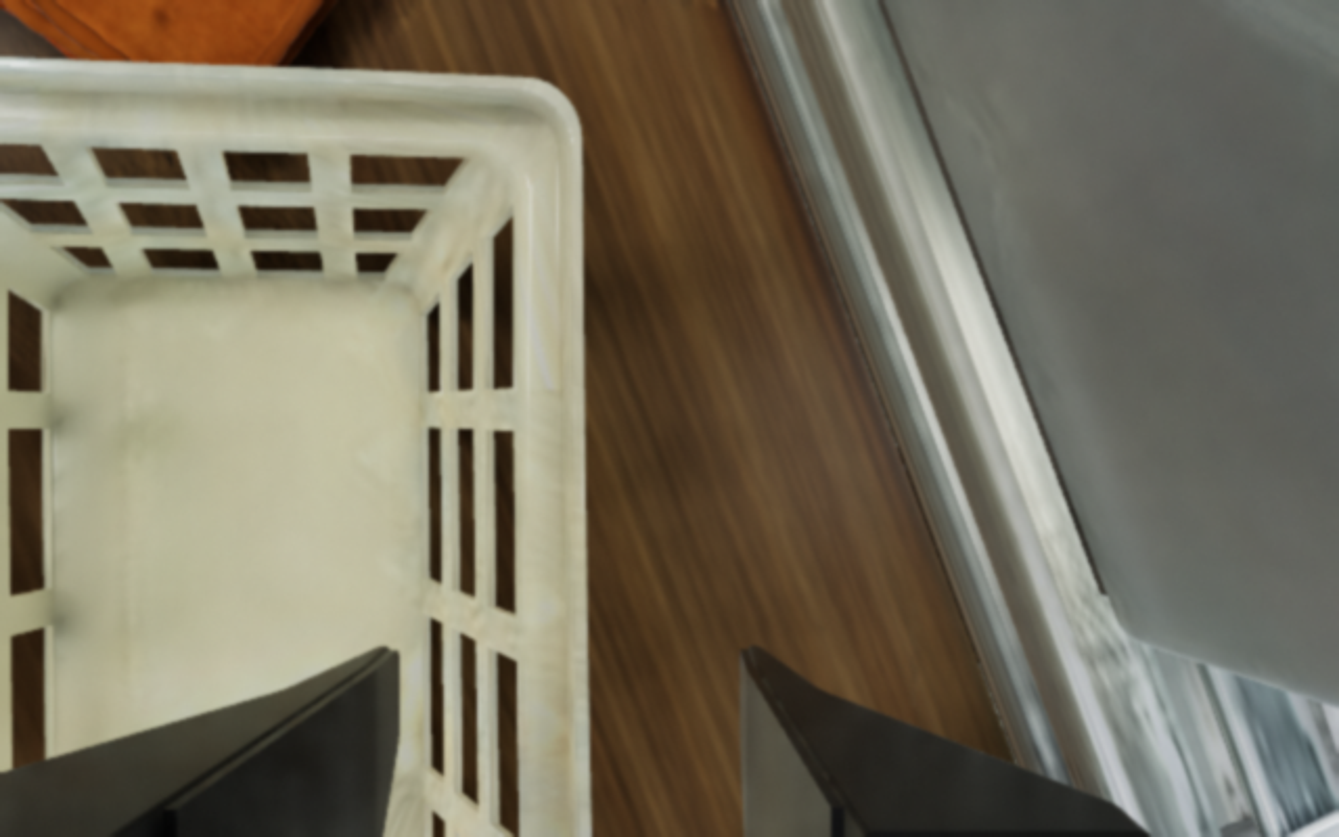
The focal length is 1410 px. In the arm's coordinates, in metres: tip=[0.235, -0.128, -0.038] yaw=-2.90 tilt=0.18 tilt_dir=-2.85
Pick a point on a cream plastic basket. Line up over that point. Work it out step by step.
Cream plastic basket: at (195, 444)
Going straight down, the gripper lands at: (557, 674)
Gap right in the image: about -0.054 m
Gap up in the image: about 0.030 m
Image right, in the arm's axes = (cos(yaw), sin(yaw)) = (cos(-2.90), sin(-2.90)) = (-0.971, -0.239)
Image up, in the arm's axes = (-sin(yaw), cos(yaw)) = (0.239, -0.971)
Move = gap right * image right + gap up * image up = -0.054 * (-0.971, -0.239) + 0.030 * (0.239, -0.971) = (0.060, -0.016) m
New position = tip + move = (0.235, -0.128) + (0.060, -0.016) = (0.295, -0.144) m
Length of the move = sqrt(0.060^2 + (-0.016)^2) = 0.062 m
Lined up already (within 0.02 m)? 0.062 >= 0.02, so no
